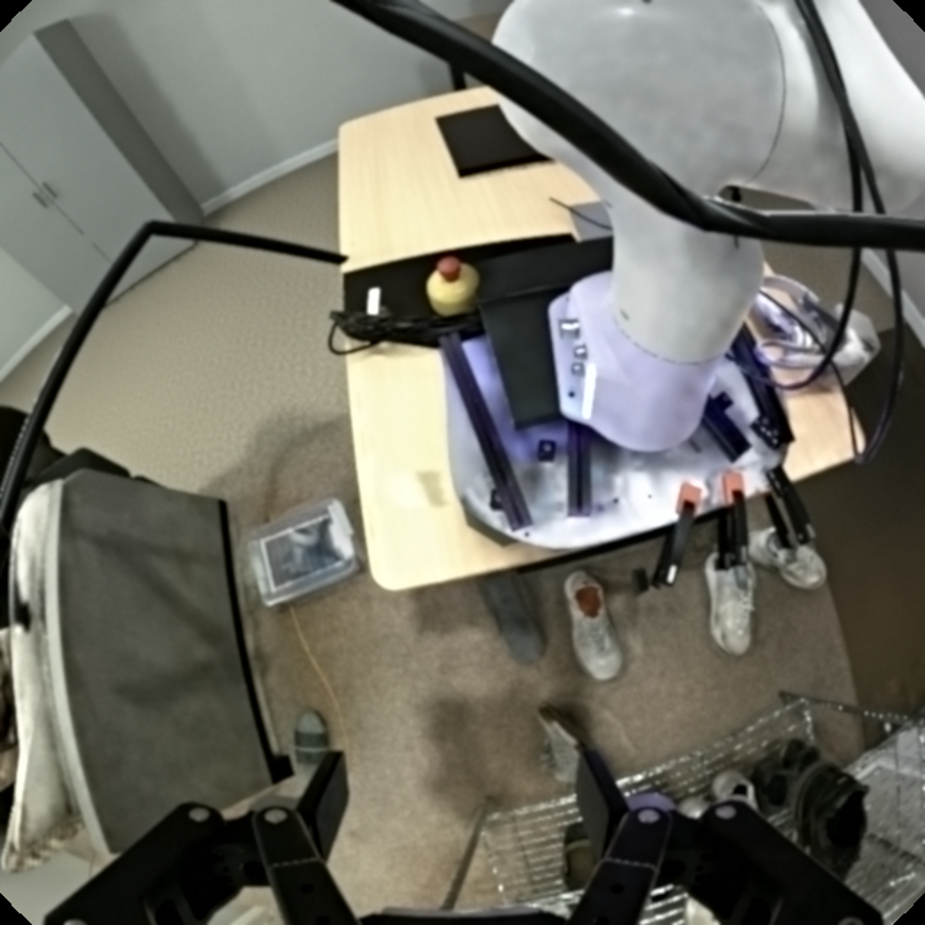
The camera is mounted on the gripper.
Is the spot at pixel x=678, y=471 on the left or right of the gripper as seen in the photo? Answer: Right
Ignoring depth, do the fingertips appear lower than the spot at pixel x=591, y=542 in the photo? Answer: Yes
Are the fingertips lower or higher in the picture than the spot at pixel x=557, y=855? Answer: Higher
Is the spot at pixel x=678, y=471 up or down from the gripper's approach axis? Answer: Up
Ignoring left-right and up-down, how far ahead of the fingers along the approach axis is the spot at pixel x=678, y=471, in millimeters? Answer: 319 mm
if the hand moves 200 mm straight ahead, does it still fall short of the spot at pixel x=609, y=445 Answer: Yes
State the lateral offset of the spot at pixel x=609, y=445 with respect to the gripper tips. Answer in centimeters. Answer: Right: 16.9 cm
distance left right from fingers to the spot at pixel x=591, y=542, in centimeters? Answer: Right: 13.9 cm
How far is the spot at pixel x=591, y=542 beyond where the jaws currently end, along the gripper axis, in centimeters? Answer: 32.1 cm
